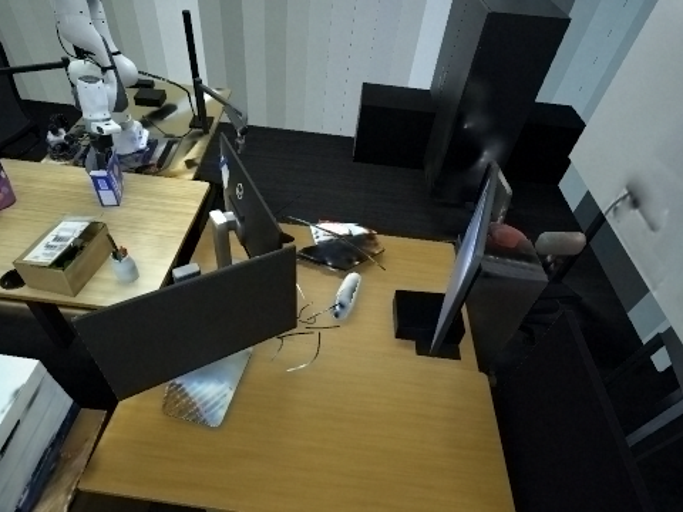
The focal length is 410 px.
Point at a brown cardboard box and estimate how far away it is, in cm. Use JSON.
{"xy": [30, 260], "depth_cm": 121.4}
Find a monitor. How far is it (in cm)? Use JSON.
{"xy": [208, 336], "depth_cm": 110.2}
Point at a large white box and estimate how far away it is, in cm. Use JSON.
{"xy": [53, 403], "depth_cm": 108.6}
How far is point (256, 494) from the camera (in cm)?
102.8
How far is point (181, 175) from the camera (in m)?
1.887
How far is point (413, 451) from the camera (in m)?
1.128
